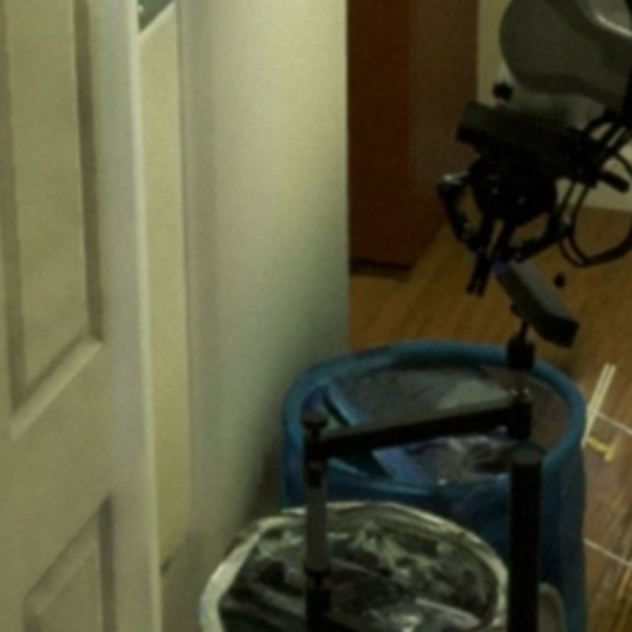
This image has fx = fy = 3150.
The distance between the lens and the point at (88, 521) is 12 feet.
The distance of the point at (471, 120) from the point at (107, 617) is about 4 feet.
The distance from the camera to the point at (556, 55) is 8 feet.
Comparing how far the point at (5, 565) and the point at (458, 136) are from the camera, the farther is the point at (5, 565).
